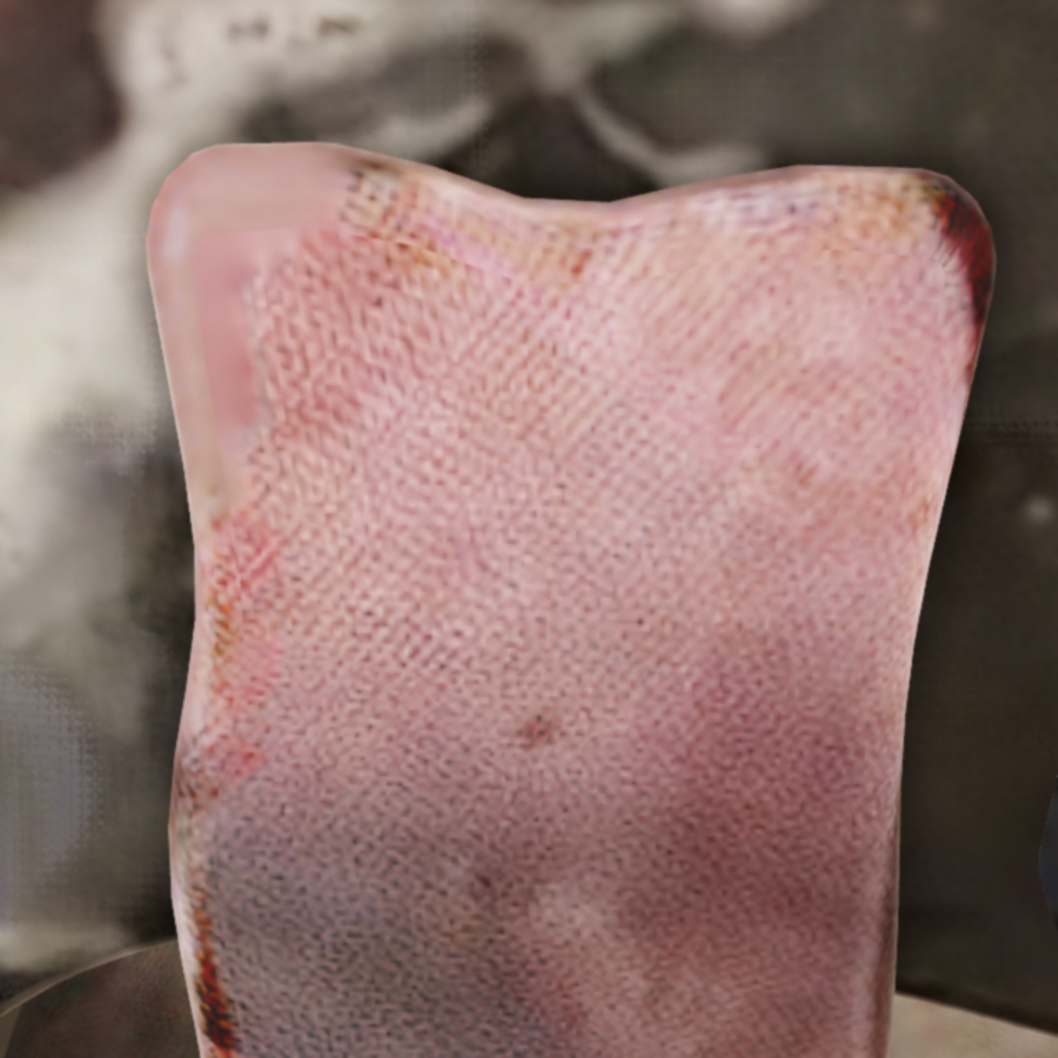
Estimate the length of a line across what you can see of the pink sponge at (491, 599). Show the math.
Real span ≈ 6.3 cm
Endpoints: (195, 599), (922, 599)
Span in pixels = 922 - 195 = 727 px
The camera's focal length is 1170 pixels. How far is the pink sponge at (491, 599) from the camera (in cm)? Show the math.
Distance = focal length · real span / span in pixels = 1170 · 6.3 / 727 = 10.1 cm
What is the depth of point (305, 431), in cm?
9.6
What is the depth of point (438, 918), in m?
0.110
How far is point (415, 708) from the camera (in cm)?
10.3
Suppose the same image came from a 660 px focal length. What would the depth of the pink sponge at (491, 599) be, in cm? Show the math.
Distance = focal length · real span / span in pixels = 660 · 6.3 / 727 = 5.7 cm
